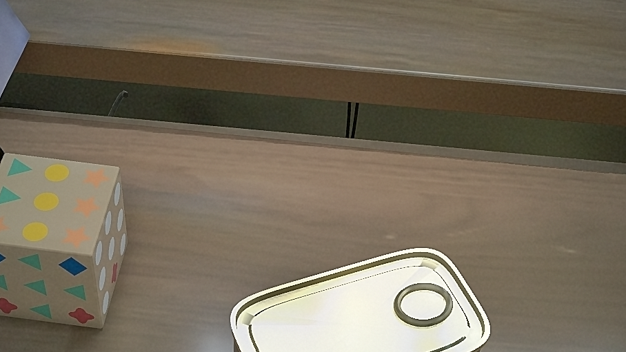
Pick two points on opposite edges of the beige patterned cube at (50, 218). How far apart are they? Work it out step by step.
Physical size ≈ 7.8 cm
Endpoints: (37, 320), (58, 159)
Size in the image = √((58 − 37)² + (320 − 159)²) = 162 px
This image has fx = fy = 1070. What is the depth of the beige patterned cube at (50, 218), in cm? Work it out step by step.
Depth = focal length × physical size / size in the image = 1070 × 7.8 / 162 = 51.5 cm
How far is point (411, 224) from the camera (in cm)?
56.8
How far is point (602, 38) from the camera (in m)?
0.611
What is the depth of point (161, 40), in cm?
59.1
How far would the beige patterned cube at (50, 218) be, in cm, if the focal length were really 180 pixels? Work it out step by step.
Depth = focal length × physical size / size in the image = 180 × 7.8 / 162 = 8.7 cm
